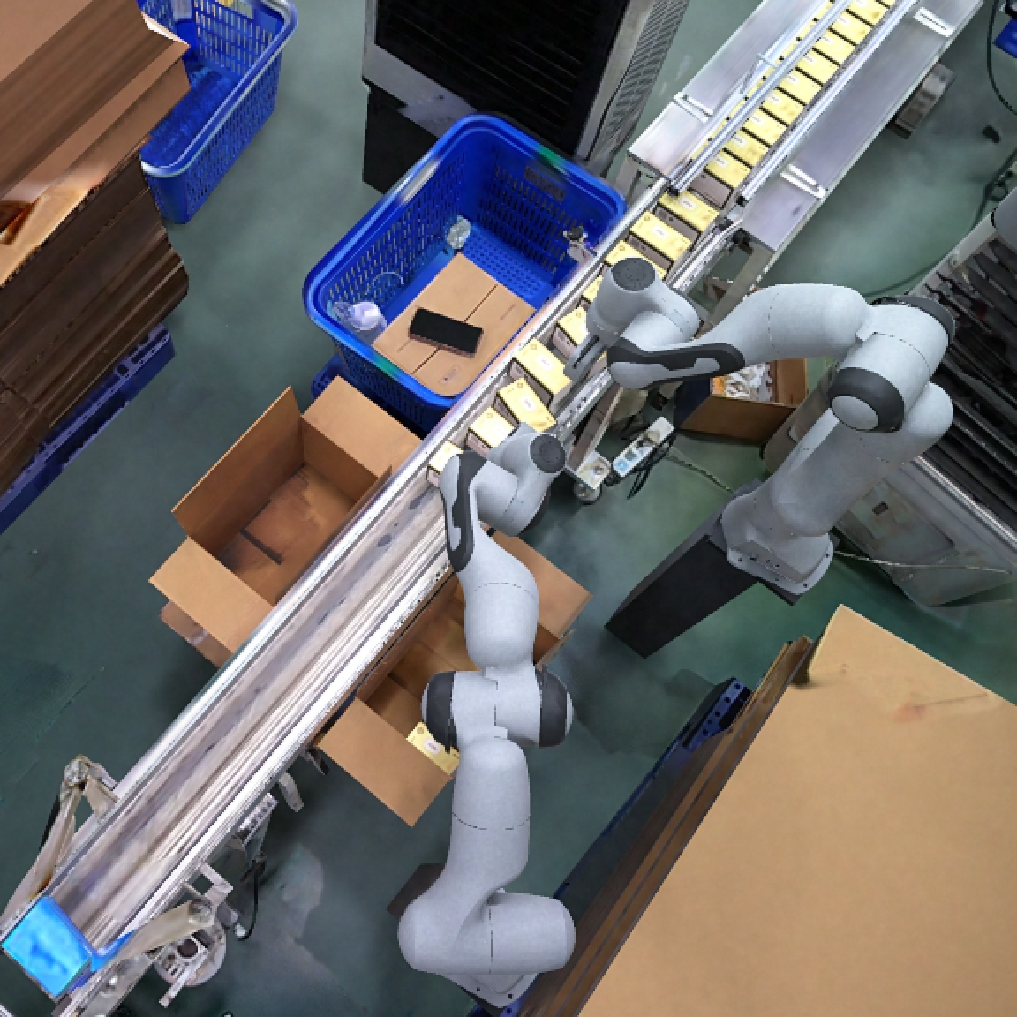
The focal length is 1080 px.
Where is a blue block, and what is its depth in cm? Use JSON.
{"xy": [62, 943], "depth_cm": 180.7}
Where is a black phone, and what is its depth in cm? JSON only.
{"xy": [463, 334], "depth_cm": 250.6}
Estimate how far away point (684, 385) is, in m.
3.15
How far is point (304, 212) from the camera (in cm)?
335.6
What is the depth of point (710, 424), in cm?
310.0
